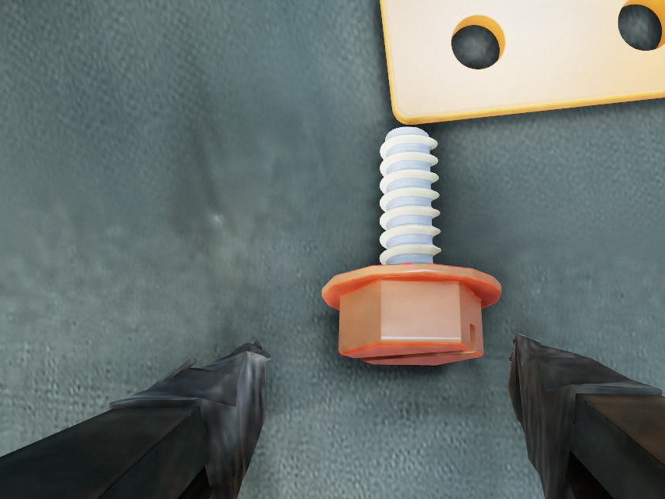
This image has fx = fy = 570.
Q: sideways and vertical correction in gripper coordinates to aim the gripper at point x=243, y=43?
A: left by 3.2 centimeters / up by 5.1 centimeters
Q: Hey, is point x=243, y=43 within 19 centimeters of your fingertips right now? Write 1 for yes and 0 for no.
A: 1
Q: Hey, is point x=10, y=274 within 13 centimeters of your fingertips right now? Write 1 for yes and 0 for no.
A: 1
